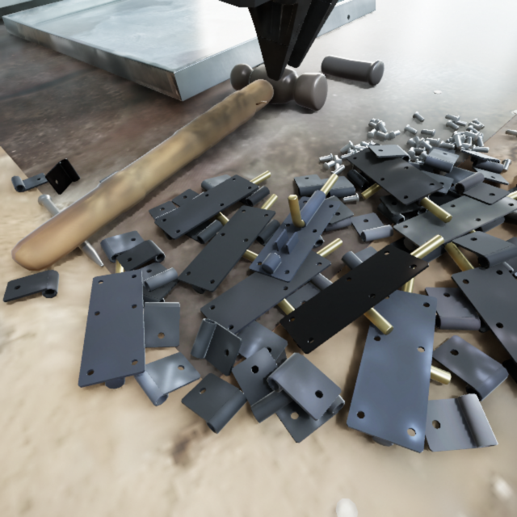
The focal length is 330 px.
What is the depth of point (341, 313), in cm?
16.2
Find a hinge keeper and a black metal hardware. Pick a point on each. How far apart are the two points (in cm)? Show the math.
Hinge keeper: pixel (217, 413), depth ~ 14.2 cm
Black metal hardware: pixel (335, 300), depth ~ 17.0 cm
Difference in the image plane ~ 7.2 cm
Depth difference = 17.0 - 14.2 = 2.8 cm
Distance = sqrt(difference in the image plane**2 + depth difference**2) = sqrt(7.2**2 + 2.8**2) = 7.7 cm
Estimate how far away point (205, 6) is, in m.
0.69
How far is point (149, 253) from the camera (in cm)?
21.5
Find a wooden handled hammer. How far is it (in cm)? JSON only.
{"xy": [190, 144], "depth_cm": 27.4}
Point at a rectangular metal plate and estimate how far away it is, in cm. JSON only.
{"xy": [250, 296], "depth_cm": 18.4}
